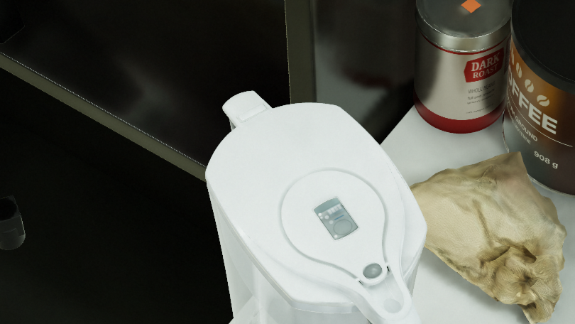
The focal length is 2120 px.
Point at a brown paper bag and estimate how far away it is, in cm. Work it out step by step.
Position in the image: (503, 205)
Opposite edges: (461, 167), (536, 323)
Span in pixels = √((536 - 461)² + (323 - 167)²) = 173 px
True span ≈ 16.2 cm
Distance from the camera = focal length × true span / span in pixels = 2120 × 16.2 / 173 = 198.5 cm
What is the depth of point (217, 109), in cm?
220.0
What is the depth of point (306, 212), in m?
1.639
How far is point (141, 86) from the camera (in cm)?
222.4
